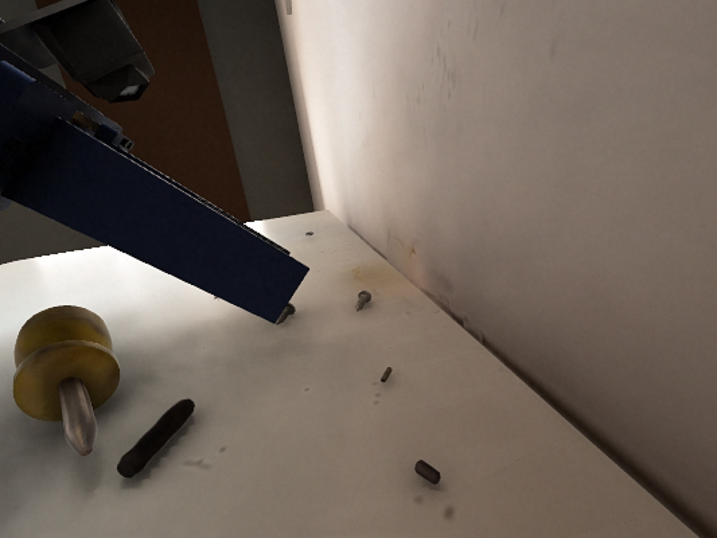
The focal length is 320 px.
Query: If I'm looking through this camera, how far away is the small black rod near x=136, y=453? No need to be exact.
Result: 8cm.
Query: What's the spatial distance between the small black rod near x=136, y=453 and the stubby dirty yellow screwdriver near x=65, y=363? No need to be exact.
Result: 5cm.
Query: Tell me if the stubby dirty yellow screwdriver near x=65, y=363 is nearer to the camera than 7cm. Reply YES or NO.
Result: NO.
